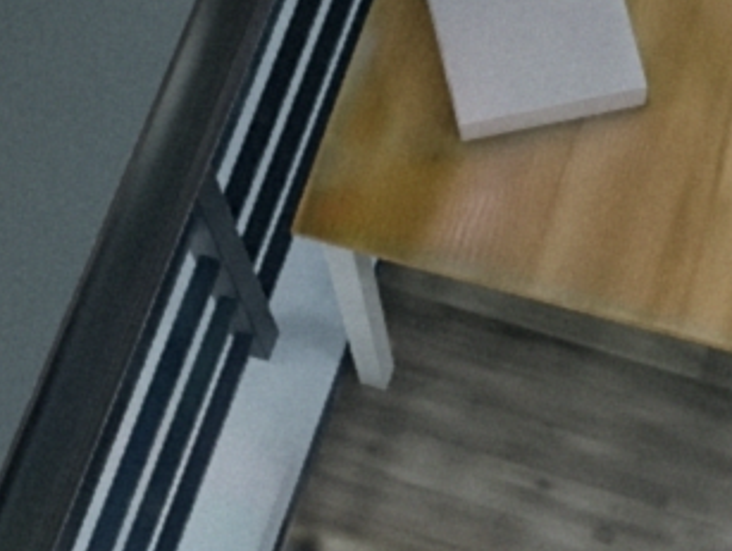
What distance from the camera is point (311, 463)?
3218mm

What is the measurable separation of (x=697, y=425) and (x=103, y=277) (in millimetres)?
1256

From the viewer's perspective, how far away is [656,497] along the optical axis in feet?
10.497

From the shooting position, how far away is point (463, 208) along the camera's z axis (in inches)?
100.71

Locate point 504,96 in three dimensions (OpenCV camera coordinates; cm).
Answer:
(17.4, -22.5, 253.8)

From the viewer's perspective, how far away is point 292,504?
318.6 cm

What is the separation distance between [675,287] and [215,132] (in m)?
0.603

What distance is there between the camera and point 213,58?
2.397 metres

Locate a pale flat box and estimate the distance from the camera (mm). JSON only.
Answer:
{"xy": [516, 20], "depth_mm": 2570}

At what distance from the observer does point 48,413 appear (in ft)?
7.452

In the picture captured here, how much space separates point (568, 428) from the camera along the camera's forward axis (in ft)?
10.646

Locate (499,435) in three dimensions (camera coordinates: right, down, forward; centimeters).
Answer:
(21.4, 25.6, 325.0)

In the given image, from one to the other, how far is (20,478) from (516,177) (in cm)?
73.5

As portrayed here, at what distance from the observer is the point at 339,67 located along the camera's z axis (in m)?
3.203

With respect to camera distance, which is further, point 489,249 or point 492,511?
point 492,511

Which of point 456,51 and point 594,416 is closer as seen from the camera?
point 456,51

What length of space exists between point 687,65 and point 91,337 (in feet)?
2.806

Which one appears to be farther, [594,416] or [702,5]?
[594,416]
